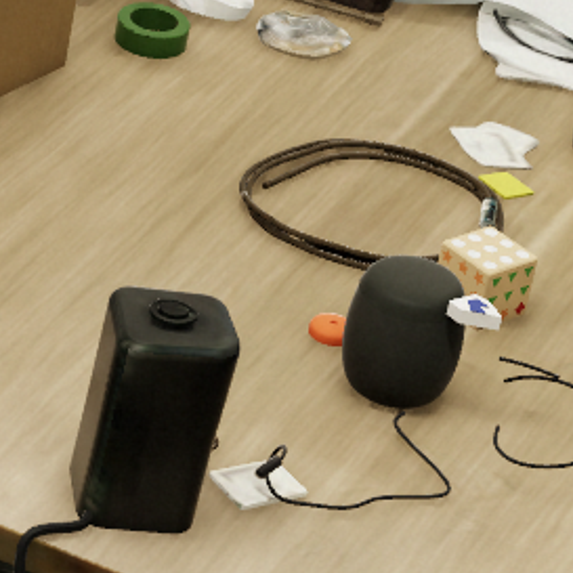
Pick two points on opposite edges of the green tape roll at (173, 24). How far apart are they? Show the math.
Actual span ≈ 6.6 cm
Endpoints: (115, 23), (188, 38)
Span in the image = √((188 − 115)² + (38 − 23)²) = 75 px
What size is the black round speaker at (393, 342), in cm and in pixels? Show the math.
Actual span ≈ 11.9 cm
Endpoints: (354, 388), (455, 273)
Span in the image = √((455 − 354)² + (388 − 273)²) = 153 px
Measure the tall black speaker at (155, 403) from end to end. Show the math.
Actual span ≈ 18.0 cm
Endpoints: (125, 530), (182, 291)
Span in the image = √((182 − 125)² + (530 − 291)²) = 246 px
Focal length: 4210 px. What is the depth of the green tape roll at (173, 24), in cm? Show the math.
Depth = focal length × actual span / span in the image = 4210 × 6.6 / 75 = 370.5 cm
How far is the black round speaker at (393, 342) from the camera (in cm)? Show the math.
Depth = focal length × actual span / span in the image = 4210 × 11.9 / 153 = 327.4 cm
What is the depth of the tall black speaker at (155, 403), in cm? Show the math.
Depth = focal length × actual span / span in the image = 4210 × 18.0 / 246 = 308.0 cm
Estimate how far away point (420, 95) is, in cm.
374.0
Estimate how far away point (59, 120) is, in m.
3.607
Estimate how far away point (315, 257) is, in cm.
347.0
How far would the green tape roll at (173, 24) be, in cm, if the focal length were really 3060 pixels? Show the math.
Depth = focal length × actual span / span in the image = 3060 × 6.6 / 75 = 269.3 cm
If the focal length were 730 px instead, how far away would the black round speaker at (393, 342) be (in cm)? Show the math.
Depth = focal length × actual span / span in the image = 730 × 11.9 / 153 = 56.8 cm
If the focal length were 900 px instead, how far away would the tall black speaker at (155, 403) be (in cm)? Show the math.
Depth = focal length × actual span / span in the image = 900 × 18.0 / 246 = 65.9 cm
